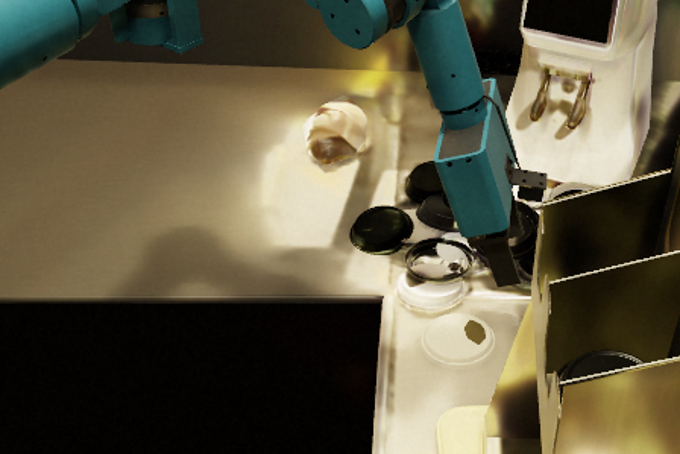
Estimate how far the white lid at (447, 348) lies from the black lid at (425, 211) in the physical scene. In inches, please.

9.9

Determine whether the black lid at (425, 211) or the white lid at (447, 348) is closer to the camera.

white lid

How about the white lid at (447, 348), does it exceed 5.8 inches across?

Nope.

